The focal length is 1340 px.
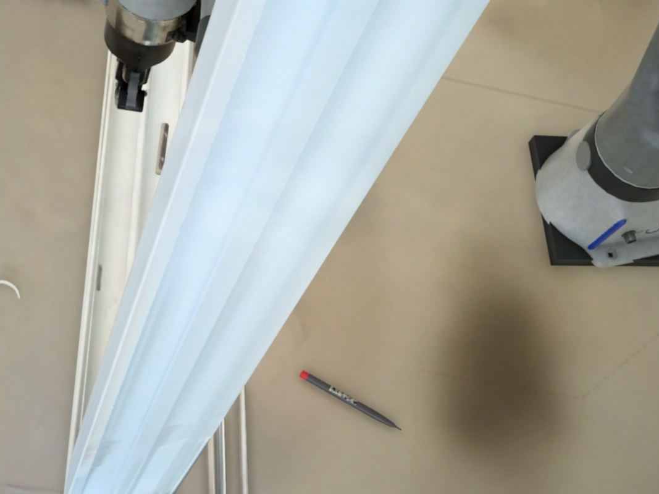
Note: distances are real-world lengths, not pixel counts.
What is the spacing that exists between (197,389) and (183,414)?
0.203 ft

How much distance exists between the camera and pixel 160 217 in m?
0.740

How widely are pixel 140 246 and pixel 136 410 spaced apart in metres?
0.225

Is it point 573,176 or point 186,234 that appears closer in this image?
point 186,234

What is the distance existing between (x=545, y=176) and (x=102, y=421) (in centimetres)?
77.6

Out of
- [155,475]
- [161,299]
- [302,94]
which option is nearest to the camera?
[302,94]

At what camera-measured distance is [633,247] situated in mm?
1643

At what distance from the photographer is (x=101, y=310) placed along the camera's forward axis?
142.3 centimetres

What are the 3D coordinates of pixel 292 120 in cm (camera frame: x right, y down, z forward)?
(-1.7, -5.8, 61.4)

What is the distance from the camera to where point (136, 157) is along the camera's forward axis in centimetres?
150.7

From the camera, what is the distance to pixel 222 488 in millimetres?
1400

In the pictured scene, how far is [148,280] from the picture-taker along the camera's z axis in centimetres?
78.7

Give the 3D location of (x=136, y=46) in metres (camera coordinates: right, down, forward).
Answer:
(-0.193, -0.201, 1.334)

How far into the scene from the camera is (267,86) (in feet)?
1.947

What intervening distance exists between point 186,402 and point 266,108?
1.441 feet

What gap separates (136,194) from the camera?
146.4 cm

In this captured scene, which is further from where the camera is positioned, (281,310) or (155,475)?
(155,475)

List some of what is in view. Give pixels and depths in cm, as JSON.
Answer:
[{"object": "long thin strip", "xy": [244, 452], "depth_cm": 142.2}, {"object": "grey marker pen", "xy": [337, 394], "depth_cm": 147.6}]
